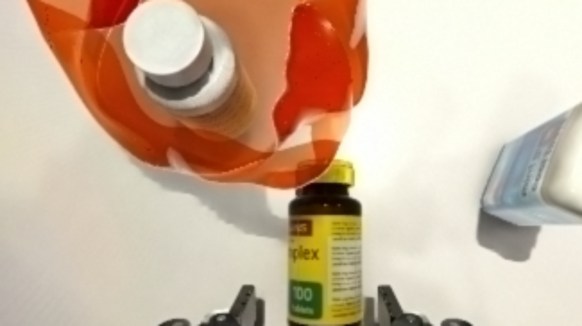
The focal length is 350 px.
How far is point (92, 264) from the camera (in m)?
0.256
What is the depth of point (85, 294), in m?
0.255
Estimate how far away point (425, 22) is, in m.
0.270
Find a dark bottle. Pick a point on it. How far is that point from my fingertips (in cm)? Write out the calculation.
Where the fingertips would meet: at (317, 299), depth ≈ 21.2 cm
Dark bottle: at (335, 235), depth ≈ 20.8 cm
Forward = object depth − fingertip depth = 20.8 − 21.2 = -0.4 cm
Right of the fingertips ≈ 1.1 cm
Down from the fingertips ≈ -3.7 cm
Straight-line distance = √(forward² + right² + down²) = √((-0.4)² + 1.1² + (-3.7)²) = 3.9 cm
